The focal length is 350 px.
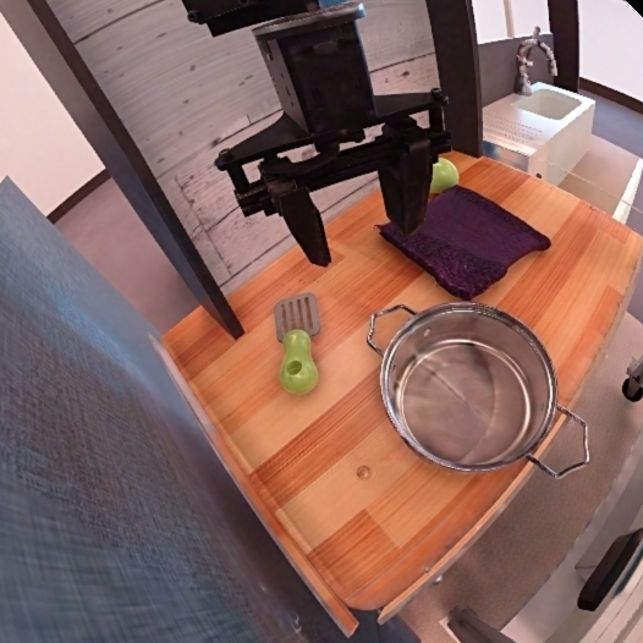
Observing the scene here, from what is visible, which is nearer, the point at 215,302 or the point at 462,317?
the point at 462,317

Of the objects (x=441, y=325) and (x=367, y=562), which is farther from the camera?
(x=441, y=325)

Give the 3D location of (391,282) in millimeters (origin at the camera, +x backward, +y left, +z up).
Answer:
(-260, -53, 29)

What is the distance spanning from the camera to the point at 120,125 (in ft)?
0.43

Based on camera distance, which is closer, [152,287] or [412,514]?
[412,514]

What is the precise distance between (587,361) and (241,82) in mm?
290

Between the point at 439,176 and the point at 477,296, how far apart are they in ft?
0.42

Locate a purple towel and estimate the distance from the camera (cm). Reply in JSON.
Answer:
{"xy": [465, 231], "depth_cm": 26.2}

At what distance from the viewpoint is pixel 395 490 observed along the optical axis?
170 mm

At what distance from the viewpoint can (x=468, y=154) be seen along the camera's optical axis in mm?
355

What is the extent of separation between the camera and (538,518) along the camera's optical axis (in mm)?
519

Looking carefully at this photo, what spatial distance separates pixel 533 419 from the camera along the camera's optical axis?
170 millimetres

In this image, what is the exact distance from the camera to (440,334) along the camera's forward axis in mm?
214

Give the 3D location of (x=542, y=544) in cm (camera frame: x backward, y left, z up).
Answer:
(-48.6, -44.3, -39.6)

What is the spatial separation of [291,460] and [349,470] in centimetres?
3.5

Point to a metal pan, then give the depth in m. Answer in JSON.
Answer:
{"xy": [498, 378], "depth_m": 0.194}

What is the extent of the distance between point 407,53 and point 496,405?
1.025ft

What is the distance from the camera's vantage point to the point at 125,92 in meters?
0.15

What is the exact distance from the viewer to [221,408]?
8.82 inches
